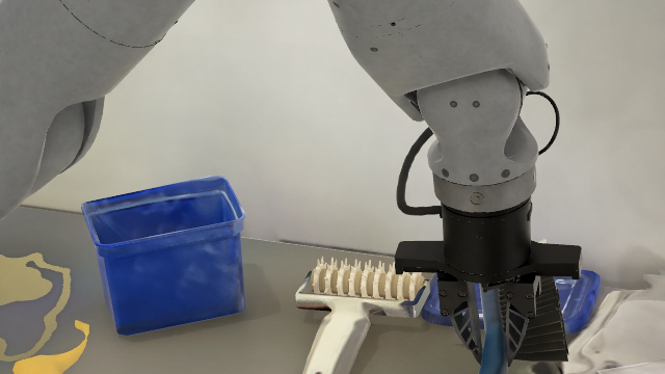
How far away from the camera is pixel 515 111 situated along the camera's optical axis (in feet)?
4.322

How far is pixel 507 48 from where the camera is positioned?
50.01 inches

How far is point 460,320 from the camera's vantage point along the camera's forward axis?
147.5 cm

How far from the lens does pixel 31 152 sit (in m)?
1.195

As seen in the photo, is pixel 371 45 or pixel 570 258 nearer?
pixel 371 45

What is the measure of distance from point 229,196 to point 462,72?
22.99 inches

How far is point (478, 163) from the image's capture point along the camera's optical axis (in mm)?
1347

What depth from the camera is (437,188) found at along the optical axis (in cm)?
138.8

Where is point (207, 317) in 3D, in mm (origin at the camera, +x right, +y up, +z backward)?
(-119, -124, -1791)

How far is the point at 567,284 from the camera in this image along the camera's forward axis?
1.799 m

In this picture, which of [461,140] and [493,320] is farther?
[493,320]

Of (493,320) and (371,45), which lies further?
(493,320)

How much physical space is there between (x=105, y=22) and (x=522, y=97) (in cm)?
33.0

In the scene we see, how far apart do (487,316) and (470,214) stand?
15.6cm

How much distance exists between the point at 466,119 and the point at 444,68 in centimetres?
6.6

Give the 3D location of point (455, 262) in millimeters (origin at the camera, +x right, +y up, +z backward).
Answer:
(93, -57, -1415)

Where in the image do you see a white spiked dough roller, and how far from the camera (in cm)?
[331, 340], 169.8 cm

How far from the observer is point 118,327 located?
177.3 cm

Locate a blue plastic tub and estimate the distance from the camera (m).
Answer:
[194,263], 1.762 m
